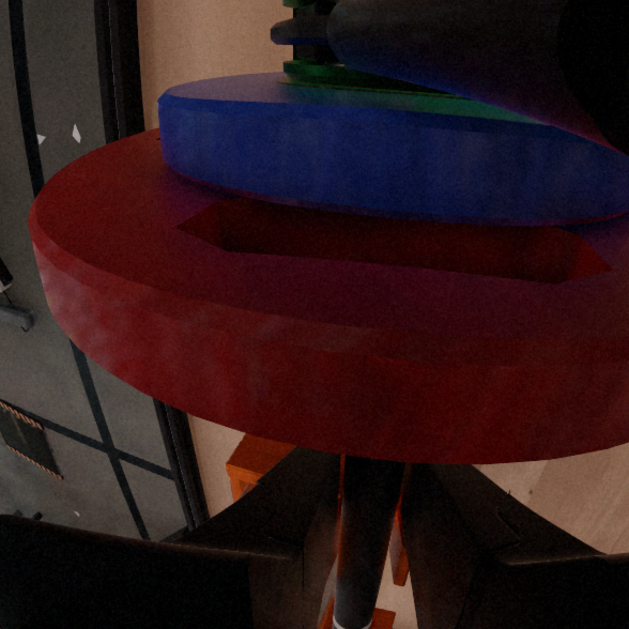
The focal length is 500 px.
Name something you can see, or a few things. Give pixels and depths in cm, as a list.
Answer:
- collar (530,17): 1.4 cm

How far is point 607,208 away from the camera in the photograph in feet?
0.128

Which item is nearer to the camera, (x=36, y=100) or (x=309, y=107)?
(x=309, y=107)

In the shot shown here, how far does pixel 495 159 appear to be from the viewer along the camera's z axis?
3.4cm

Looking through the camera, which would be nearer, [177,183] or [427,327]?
[427,327]

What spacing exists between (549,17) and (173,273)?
0.083 feet

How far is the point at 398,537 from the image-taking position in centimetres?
11.2

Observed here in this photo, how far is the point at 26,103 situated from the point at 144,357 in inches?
67.84

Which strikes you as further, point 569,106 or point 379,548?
point 379,548

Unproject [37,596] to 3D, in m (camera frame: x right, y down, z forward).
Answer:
(-0.026, 0.026, 0.036)

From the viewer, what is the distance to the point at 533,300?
2.8 cm

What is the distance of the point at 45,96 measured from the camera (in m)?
1.287

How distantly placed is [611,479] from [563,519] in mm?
58

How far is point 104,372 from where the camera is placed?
1.840 metres

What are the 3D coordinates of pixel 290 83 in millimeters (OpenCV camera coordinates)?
(-3, -26, 53)

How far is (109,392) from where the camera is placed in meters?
1.893

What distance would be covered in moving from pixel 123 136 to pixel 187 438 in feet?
0.896

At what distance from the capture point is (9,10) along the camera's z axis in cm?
116.3
